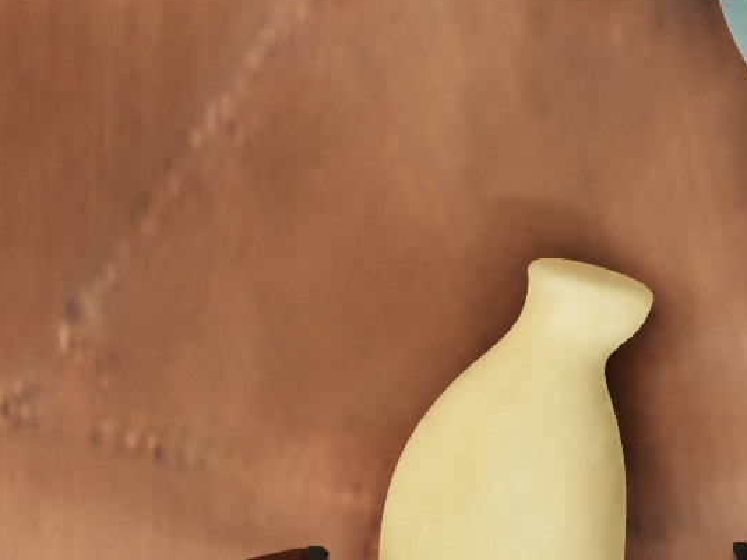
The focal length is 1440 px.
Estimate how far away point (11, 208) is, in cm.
19.6
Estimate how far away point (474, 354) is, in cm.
20.5
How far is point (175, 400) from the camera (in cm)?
20.7
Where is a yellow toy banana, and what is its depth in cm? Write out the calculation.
Position in the image: (469, 557)
Edge pixels: (396, 464), (625, 484)
Apparent span = √((625 - 396)² + (484 - 464)²) = 230 px
Actual span ≈ 3.0 cm
Depth = focal length × actual span / apparent span = 1440 × 3.0 / 230 = 18.8 cm
